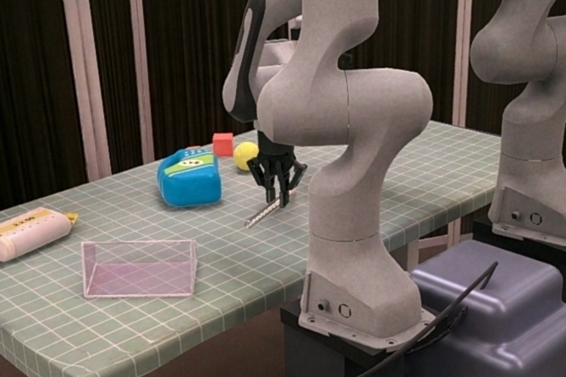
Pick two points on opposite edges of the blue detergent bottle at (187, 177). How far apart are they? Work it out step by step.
Physical span ≈ 14.1 cm
Edges: (157, 180), (219, 174)
Apparent span = √((219 − 157)² + (180 − 174)²) = 62 px
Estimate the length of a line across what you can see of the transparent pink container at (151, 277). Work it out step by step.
Physical span ≈ 20.5 cm
Edges: (82, 270), (196, 268)
Apparent span = √((196 − 82)² + (270 − 268)²) = 114 px
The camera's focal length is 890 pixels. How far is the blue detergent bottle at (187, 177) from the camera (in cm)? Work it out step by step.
Distance from the camera = focal length × physical span ÷ apparent span = 890 × 14.1 ÷ 62 = 202.4 cm
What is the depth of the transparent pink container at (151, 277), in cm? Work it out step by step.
Distance from the camera = focal length × physical span ÷ apparent span = 890 × 20.5 ÷ 114 = 160.0 cm
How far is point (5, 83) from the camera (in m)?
2.150
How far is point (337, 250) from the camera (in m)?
1.351
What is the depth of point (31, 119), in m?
2.199
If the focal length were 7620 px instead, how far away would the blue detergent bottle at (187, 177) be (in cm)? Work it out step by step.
Distance from the camera = focal length × physical span ÷ apparent span = 7620 × 14.1 ÷ 62 = 1732.9 cm
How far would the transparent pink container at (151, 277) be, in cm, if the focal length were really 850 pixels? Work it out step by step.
Distance from the camera = focal length × physical span ÷ apparent span = 850 × 20.5 ÷ 114 = 152.9 cm
